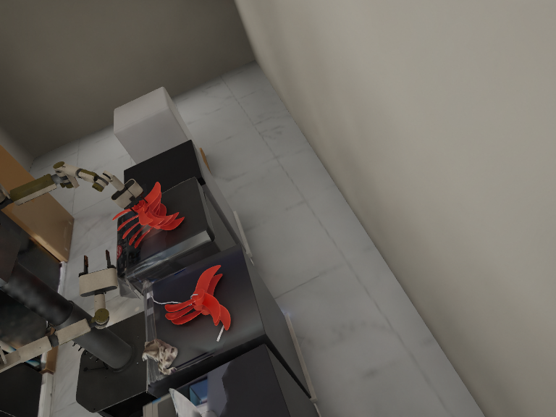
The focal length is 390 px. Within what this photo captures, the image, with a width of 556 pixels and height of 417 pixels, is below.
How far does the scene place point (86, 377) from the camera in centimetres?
246.4

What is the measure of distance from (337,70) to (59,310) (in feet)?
6.168

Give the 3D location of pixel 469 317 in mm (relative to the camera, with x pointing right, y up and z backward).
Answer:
(782, -445, -1582)

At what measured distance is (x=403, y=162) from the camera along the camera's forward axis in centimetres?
155.8

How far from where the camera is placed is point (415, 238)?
184.7cm

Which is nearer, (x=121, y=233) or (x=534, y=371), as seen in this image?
(x=534, y=371)

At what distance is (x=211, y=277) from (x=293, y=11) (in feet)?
5.235

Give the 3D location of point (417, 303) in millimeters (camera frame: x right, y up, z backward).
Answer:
(858, -586, -2384)

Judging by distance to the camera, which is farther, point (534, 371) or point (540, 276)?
point (534, 371)

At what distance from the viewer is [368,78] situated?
1542 millimetres

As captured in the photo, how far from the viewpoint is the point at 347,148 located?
241.4 centimetres

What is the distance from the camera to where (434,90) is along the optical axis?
3.532 feet

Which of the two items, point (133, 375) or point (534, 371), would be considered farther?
point (133, 375)

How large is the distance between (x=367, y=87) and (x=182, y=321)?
136.0 centimetres

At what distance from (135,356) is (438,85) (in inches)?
91.44

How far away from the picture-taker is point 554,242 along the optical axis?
2.788ft

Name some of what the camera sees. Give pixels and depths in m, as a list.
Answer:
- beige cloth (157, 345): 1.833 m
- red fan blade (141, 208): 2.149 m

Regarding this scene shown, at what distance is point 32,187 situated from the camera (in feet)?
6.662
